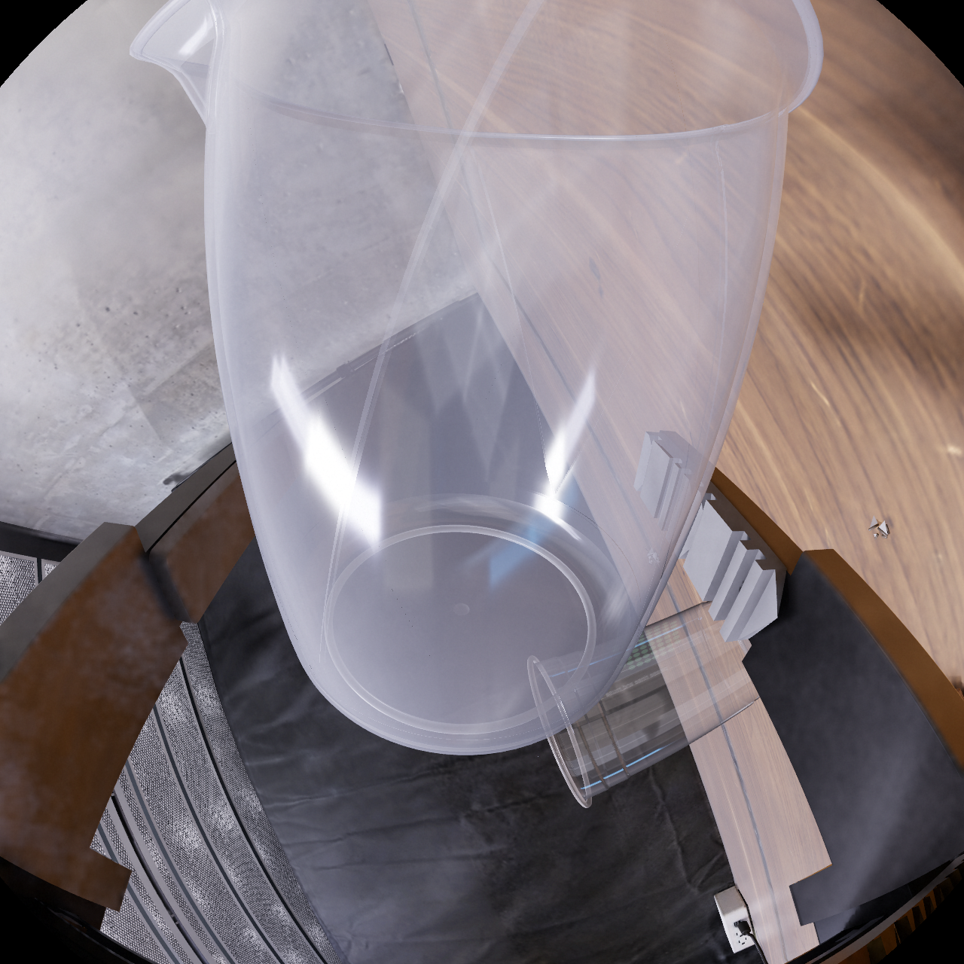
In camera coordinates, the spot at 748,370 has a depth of 0.127 m.
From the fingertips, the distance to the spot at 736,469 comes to 0.141 m.
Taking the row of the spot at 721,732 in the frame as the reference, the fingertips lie above it.
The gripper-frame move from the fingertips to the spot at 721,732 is 0.240 m to the right, 0.341 m down and 0.098 m forward.
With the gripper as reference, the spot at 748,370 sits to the right.
